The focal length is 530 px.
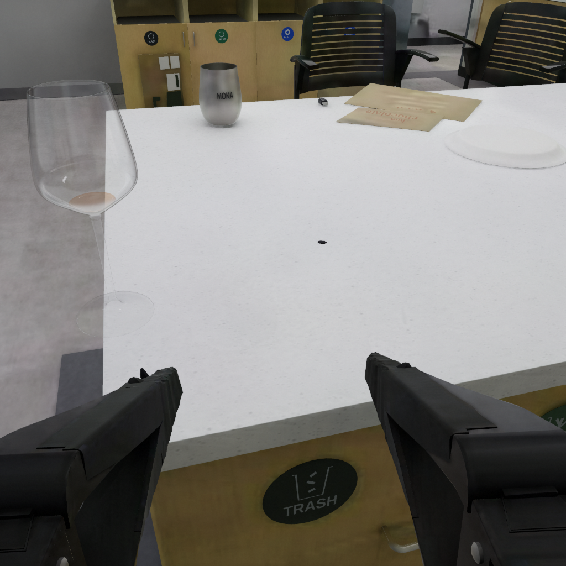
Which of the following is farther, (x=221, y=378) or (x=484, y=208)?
(x=484, y=208)

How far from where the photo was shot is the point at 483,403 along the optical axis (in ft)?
0.35

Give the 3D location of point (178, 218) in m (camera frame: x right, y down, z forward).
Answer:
(-0.145, -0.089, 0.727)

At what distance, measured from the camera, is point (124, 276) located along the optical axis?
603 mm

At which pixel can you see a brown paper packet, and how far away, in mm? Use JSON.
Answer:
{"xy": [426, 99], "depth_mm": 1266}

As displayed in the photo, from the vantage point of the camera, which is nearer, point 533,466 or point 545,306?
point 533,466

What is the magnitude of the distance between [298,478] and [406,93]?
1.08m

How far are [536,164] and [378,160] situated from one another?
0.27 meters

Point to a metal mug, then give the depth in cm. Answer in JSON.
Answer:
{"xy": [213, 99], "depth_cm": 103.6}

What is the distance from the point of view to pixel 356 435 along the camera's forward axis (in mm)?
506

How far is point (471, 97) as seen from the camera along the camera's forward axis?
4.288 feet

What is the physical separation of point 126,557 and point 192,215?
0.64 m

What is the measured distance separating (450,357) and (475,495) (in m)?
0.43

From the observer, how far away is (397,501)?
591 mm

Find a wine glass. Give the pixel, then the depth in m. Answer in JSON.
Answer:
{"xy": [77, 161], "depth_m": 0.411}

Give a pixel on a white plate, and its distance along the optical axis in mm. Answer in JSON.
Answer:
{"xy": [544, 151], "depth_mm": 923}

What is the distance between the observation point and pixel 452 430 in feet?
0.29

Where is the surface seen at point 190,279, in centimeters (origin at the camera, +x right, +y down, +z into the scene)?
(-10.5, -0.4, 59.9)

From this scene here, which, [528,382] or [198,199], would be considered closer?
[528,382]

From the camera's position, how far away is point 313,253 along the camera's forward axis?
25.61 inches

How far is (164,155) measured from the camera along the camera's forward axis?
36.78 inches
